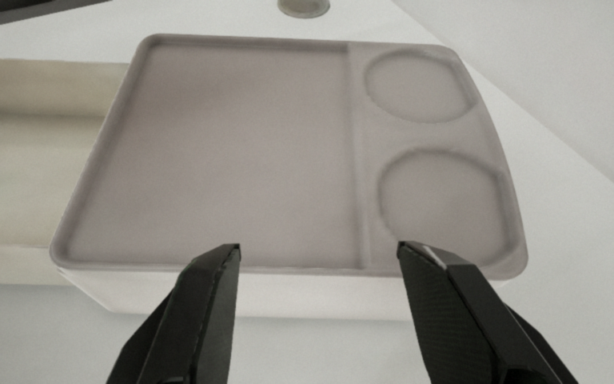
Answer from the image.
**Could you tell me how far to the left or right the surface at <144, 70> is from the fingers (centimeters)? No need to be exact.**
12 centimeters to the left

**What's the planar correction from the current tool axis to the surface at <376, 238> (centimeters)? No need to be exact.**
3 centimeters to the right and 4 centimeters down

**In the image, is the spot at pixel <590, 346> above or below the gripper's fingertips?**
Below

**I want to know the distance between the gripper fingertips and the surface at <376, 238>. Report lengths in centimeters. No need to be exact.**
9 centimeters

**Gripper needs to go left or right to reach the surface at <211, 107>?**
Left

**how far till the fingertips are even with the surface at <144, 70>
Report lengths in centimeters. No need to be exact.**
19 centimeters

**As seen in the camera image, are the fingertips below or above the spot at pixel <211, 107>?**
Below

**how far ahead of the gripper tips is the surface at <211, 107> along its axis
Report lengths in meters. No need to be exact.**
0.16 meters

